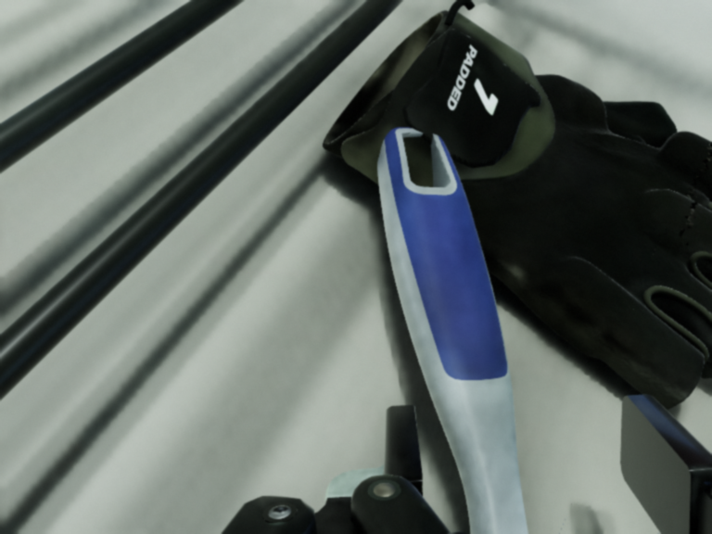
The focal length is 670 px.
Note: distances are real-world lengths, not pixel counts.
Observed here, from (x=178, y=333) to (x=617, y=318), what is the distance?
0.132m

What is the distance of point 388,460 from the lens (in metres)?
0.137

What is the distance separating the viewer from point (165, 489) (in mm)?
164

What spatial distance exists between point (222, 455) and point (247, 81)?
0.502 feet

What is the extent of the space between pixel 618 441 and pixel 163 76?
20.4 centimetres

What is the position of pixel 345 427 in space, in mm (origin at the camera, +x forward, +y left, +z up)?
(186, 3, -45)

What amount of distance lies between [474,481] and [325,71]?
0.128 meters

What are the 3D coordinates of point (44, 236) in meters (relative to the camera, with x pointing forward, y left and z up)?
(0.199, 0.093, 0.009)

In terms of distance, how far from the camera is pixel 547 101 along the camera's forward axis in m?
0.260

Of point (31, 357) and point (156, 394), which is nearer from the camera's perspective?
point (31, 357)

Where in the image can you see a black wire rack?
(155, 219)

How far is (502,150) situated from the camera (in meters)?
0.232

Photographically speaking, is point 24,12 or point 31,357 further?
point 24,12

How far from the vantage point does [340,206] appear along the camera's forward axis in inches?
9.29

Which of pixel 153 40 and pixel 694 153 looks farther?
pixel 694 153

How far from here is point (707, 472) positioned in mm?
126

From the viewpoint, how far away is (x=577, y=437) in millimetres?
203

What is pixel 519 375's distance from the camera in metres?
0.211
